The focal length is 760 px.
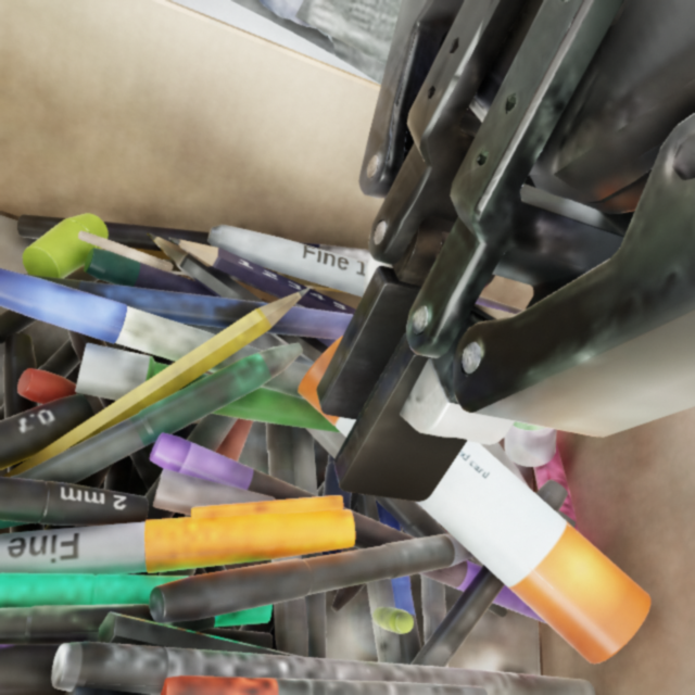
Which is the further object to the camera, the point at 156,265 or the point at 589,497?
the point at 589,497

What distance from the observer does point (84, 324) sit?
20.4cm

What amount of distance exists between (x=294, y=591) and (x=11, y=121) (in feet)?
0.585

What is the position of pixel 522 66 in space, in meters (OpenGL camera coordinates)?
(0.026, 0.041, -0.112)

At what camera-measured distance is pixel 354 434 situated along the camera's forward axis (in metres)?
0.155

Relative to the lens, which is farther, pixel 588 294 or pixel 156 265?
pixel 156 265

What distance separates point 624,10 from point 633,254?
0.038 metres

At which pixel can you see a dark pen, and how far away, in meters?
(252, 586), 0.166 meters

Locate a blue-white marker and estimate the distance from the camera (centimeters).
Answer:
(106, 326), 20.6 centimeters

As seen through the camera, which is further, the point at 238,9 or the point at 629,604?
the point at 238,9

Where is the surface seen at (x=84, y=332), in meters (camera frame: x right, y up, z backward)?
(-0.071, 0.004, -0.207)

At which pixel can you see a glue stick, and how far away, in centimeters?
[581,578], 19.4 centimeters

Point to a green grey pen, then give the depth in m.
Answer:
(106,443), 0.194 m

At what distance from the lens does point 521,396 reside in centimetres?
10.8

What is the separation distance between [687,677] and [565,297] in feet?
0.454

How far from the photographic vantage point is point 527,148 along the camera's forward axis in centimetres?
11.2

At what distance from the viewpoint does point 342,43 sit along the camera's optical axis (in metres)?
1.229

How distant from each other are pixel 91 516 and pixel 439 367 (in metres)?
0.097

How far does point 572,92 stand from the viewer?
0.108 m

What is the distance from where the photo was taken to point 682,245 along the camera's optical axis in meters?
0.083

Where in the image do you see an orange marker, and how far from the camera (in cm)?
(189, 550), 18.0 cm

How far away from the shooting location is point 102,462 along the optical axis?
7.66 inches
